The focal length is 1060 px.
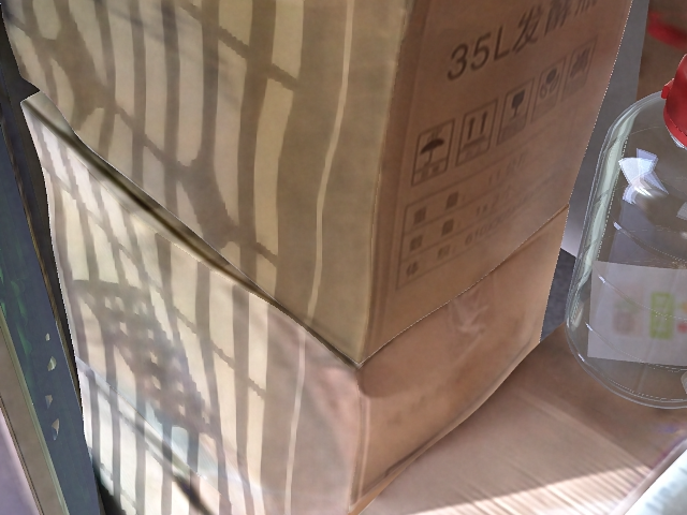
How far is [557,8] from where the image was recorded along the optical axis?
2.653 feet

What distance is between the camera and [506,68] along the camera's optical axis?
79.9 centimetres

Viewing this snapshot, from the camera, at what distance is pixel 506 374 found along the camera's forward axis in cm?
113.5

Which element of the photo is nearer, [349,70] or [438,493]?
[349,70]

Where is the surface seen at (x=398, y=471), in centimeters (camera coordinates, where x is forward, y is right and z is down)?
(106.1, 5.5, 21.4)

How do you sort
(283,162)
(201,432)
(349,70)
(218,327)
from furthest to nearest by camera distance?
1. (201,432)
2. (218,327)
3. (283,162)
4. (349,70)

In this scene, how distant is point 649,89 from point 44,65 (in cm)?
63.5

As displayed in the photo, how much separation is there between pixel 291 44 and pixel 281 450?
46.7cm

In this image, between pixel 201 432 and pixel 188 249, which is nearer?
pixel 188 249

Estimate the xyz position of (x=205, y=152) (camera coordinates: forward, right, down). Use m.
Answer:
(0.922, -0.120, -0.091)

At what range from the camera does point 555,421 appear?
3.479 ft

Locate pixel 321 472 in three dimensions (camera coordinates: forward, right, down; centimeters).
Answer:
(104.1, -2.2, 21.1)

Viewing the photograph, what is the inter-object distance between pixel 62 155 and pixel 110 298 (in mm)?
212

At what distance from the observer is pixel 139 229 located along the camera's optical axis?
1.074 meters

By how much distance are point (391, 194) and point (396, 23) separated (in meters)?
0.152

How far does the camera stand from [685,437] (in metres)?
1.041

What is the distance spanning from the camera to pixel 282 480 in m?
1.114

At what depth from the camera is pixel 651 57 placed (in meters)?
1.088

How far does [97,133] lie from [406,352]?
393 mm

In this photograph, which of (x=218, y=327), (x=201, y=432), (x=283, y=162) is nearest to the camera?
(x=283, y=162)

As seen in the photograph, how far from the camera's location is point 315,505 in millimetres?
1087

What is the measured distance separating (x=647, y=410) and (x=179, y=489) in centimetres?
64.3

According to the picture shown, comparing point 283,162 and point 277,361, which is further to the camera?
point 277,361
